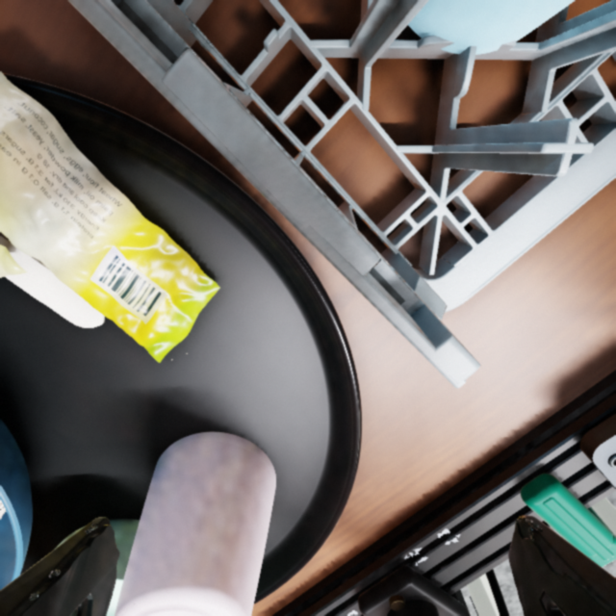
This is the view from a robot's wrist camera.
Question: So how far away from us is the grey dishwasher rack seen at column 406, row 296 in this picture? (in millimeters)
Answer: It's roughly 126 mm from the lens.

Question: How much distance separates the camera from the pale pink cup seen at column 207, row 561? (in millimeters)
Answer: Somewhere near 167 mm.

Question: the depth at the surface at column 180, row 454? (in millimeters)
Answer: About 219 mm from the camera.

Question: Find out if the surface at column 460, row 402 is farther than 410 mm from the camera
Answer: no

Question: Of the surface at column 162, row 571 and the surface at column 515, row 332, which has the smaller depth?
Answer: Looks like the surface at column 162, row 571.

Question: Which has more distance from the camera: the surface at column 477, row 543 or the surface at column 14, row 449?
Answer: That's the surface at column 477, row 543.

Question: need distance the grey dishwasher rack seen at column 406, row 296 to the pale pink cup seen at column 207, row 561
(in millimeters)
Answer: About 141 mm.

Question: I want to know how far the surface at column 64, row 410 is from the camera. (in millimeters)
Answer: Around 223 mm.

